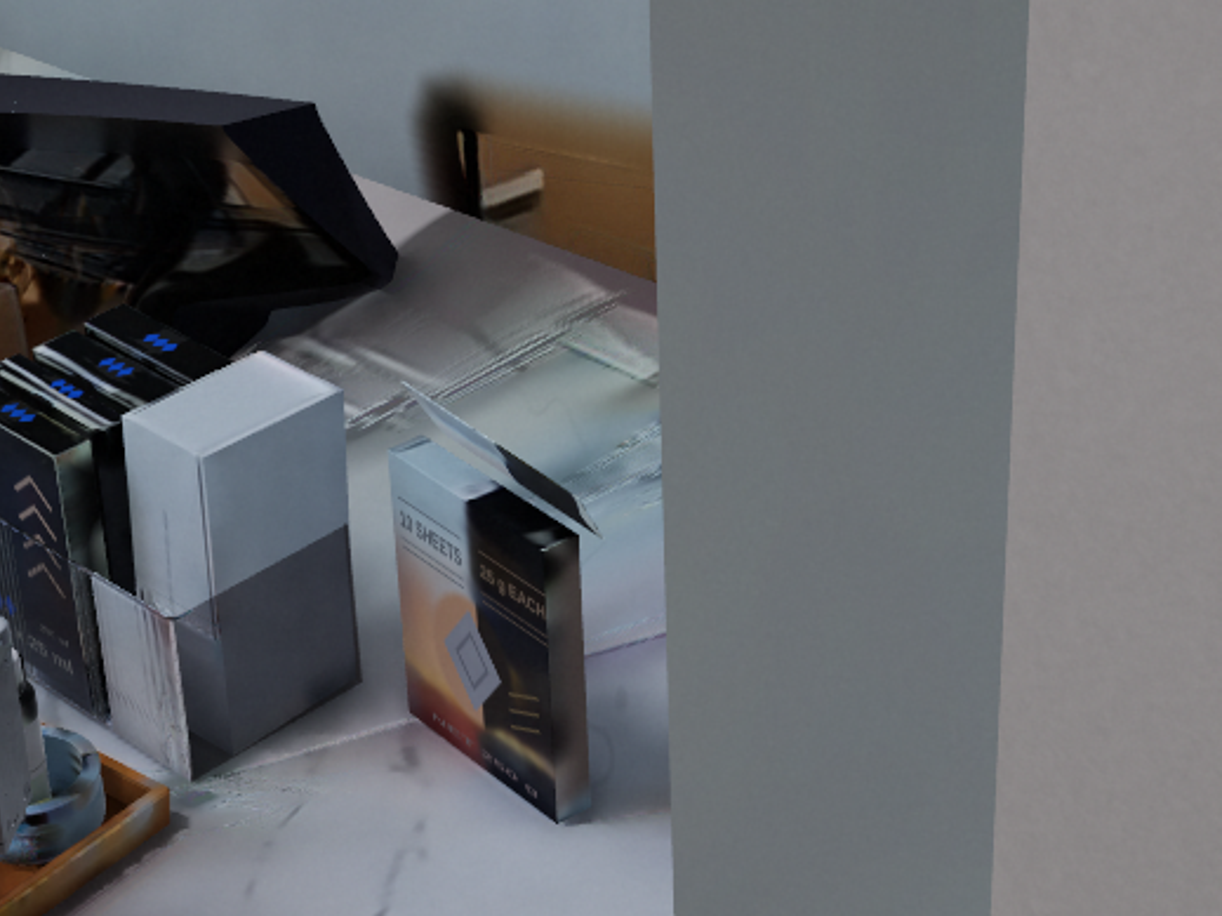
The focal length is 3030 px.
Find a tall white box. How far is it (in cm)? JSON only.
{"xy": [262, 453], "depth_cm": 151.9}
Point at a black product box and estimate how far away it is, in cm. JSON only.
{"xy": [10, 453], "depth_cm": 157.3}
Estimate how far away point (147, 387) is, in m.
1.591
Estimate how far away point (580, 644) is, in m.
1.468
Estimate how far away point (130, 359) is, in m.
1.635
